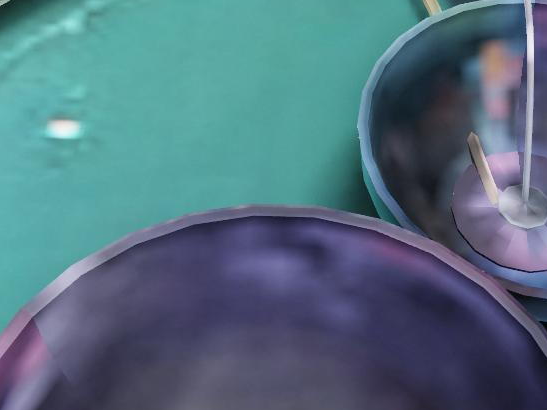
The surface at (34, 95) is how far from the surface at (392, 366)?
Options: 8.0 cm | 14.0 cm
14.0 cm
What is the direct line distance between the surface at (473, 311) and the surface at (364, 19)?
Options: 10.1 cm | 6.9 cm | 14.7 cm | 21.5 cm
14.7 cm
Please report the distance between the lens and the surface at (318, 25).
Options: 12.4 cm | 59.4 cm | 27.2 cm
27.2 cm
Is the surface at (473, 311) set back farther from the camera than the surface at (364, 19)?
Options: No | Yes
No
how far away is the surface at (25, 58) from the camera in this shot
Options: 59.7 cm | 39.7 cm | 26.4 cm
26.4 cm
